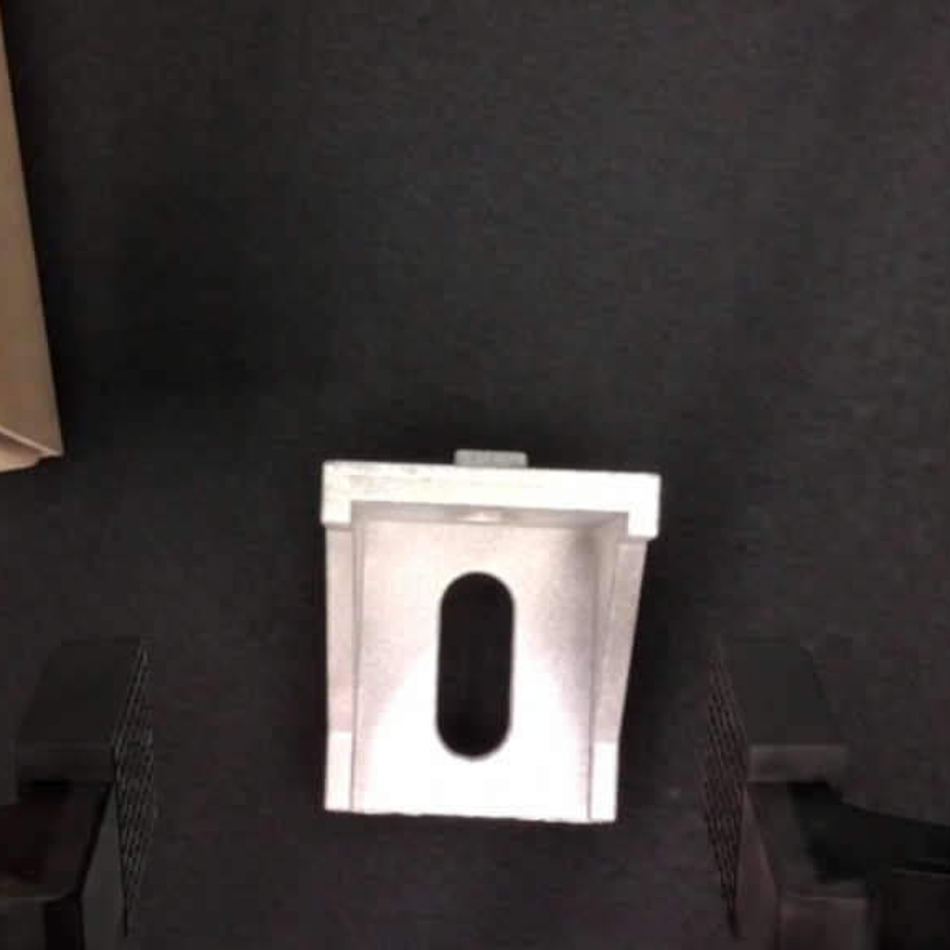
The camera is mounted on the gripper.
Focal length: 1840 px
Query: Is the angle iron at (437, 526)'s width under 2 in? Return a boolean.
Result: True
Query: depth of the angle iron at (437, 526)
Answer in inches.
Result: I'd estimate 8.8 in.
